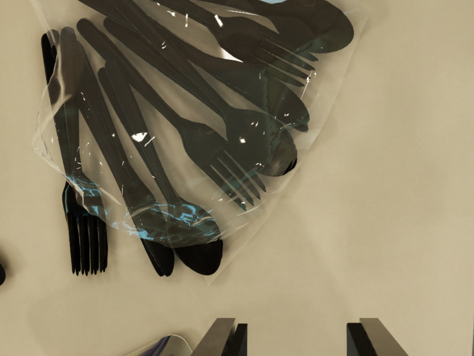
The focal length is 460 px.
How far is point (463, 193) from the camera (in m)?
0.31
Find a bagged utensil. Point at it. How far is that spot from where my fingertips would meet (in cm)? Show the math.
Where the fingertips would meet: pixel (297, 350), depth ~ 10.0 cm
Bagged utensil: pixel (49, 57), depth ~ 28.1 cm
Forward = object depth - fingertip depth = 28.1 - 10.0 = 18.1 cm
Right of the fingertips ~ -14.9 cm
Down from the fingertips ~ -9.6 cm
Straight-line distance = sqrt(forward**2 + right**2 + down**2) = sqrt(18.1**2 + (-14.9)**2 + (-9.6)**2) = 25.3 cm
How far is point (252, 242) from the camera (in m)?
0.31
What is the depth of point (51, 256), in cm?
31.2
